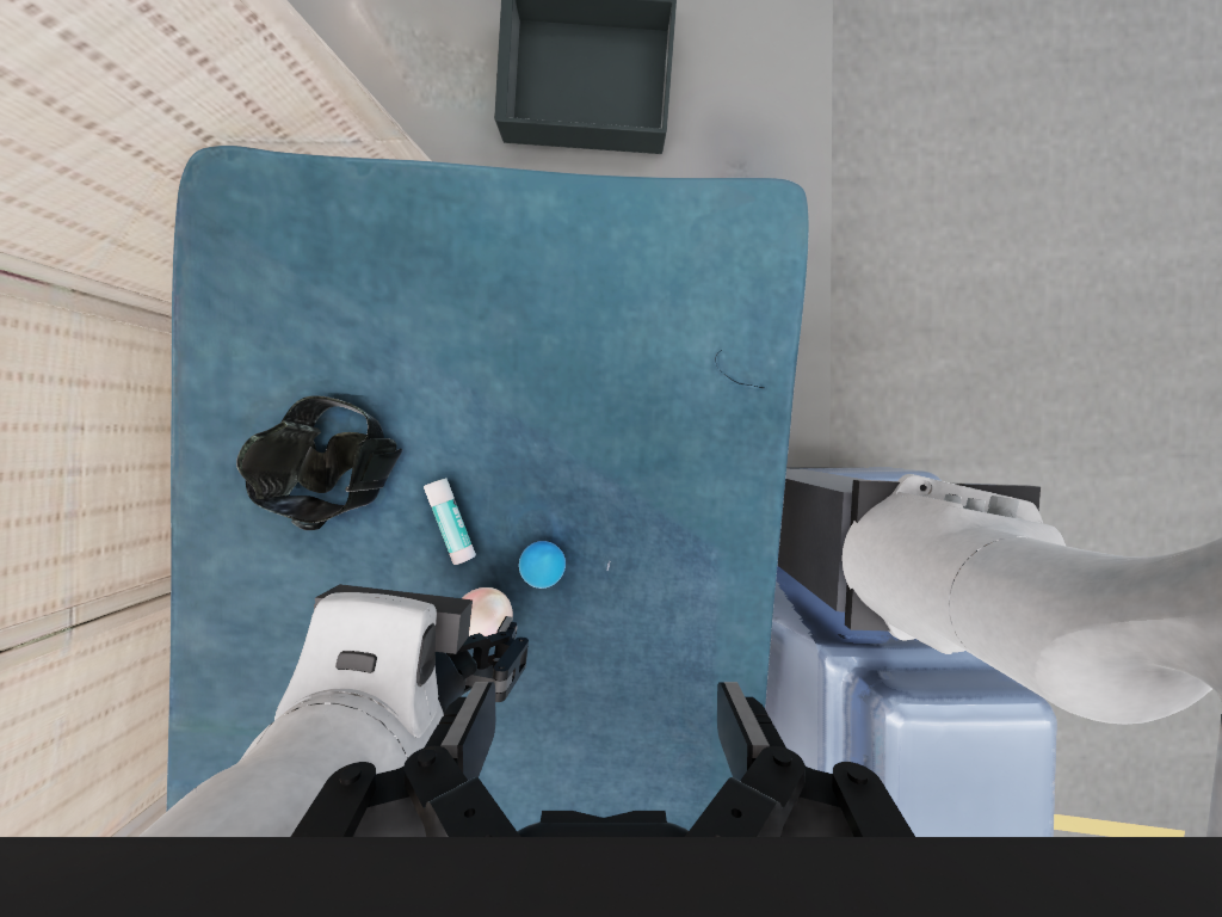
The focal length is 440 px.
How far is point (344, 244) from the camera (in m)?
0.498
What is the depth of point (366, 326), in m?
0.502
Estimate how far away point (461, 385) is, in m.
0.505
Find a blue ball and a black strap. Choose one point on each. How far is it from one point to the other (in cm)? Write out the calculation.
Blue ball: at (543, 561), depth ~ 47.0 cm
Black strap: at (265, 468), depth ~ 46.5 cm
Difference in the image plane ~ 30.7 cm
Depth difference = 47.0 - 46.5 = 0.5 cm
Straight-line distance = sqrt(difference in the image plane**2 + depth difference**2) = sqrt(30.7**2 + 0.5**2) = 30.7 cm
